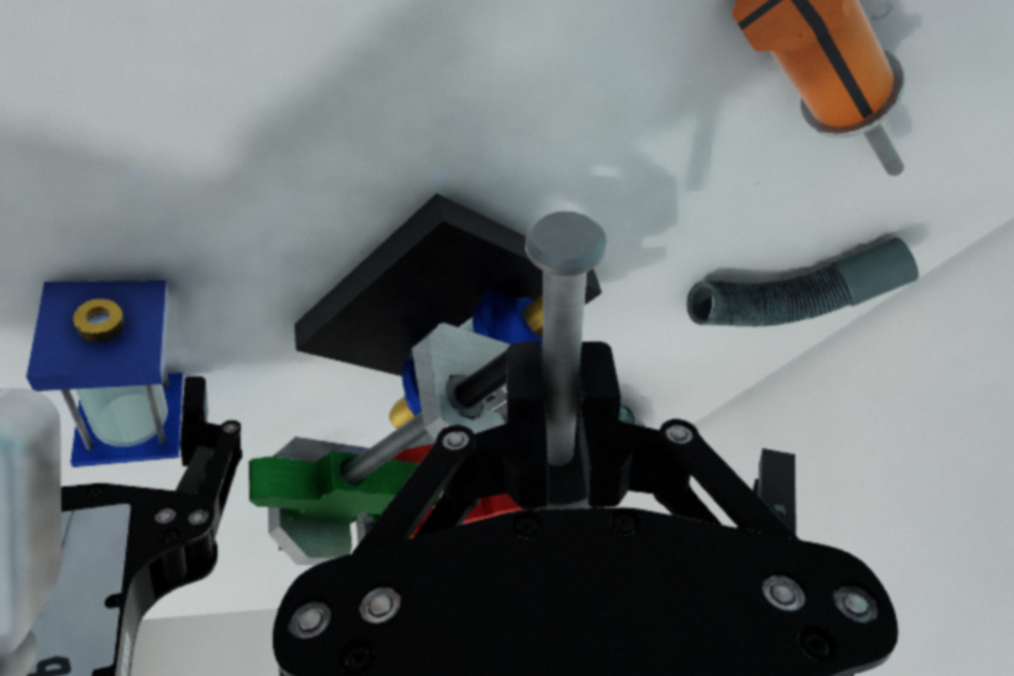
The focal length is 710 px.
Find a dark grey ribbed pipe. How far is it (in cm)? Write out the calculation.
Position in the image: (838, 283)
Edges: (688, 315), (916, 263)
Size in pixels = √((916 - 688)² + (315 - 263)²) = 234 px
Actual size ≈ 13.2 cm
Distance from the camera = focal length × actual size / size in pixels = 710 × 13.2 / 234 = 40.1 cm
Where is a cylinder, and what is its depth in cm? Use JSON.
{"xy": [88, 355], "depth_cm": 28.4}
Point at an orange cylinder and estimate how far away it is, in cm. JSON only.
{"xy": [822, 50], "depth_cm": 24.1}
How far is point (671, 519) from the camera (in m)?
0.117
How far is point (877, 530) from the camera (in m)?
0.489
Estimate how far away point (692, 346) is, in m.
0.488
